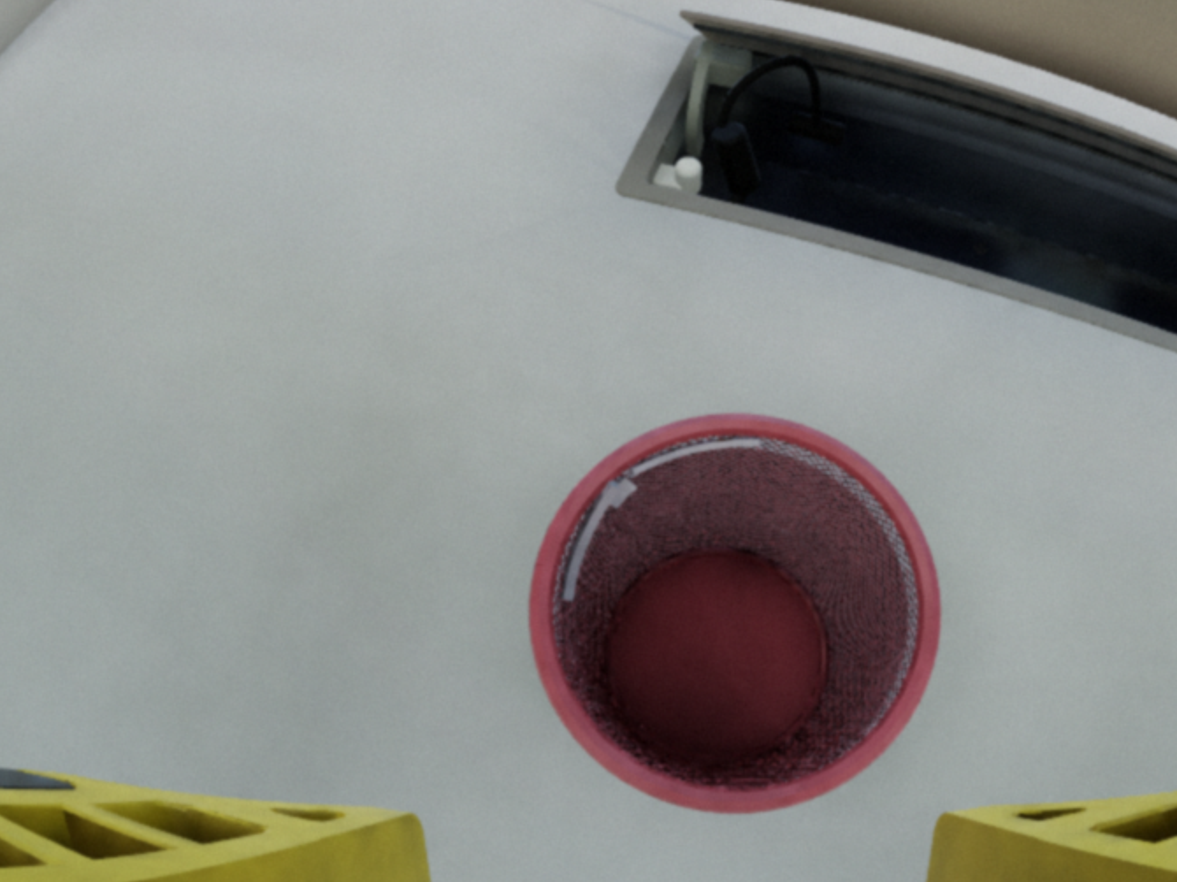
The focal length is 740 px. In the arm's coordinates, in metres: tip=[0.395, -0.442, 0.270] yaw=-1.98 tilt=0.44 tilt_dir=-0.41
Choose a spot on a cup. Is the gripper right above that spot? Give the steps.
Cup: pixel (754, 549)
Going straight down, the gripper lands at: (677, 786)
Gap right in the picture ≈ 0.026 m
Gap up in the picture ≈ 0.082 m
Picture right, in the arm's axes = (cos(yaw), sin(yaw)) = (cos(-1.98), sin(-1.98)) = (-0.398, -0.917)
Picture up, in the arm's axes = (-sin(yaw), cos(yaw)) = (0.917, -0.398)
Move = gap right × picture right + gap up × picture up = 0.026 × (-0.398, -0.917) + 0.082 × (0.917, -0.398) = (0.065, -0.056) m
Goal = tip + move = (0.395, -0.442) + (0.065, -0.056) = (0.460, -0.498) m
Distance to move = √(0.065² + (-0.056)²) = 0.086 m
Lined up (within 0.02 m)? 0.086 ≥ 0.02, so no
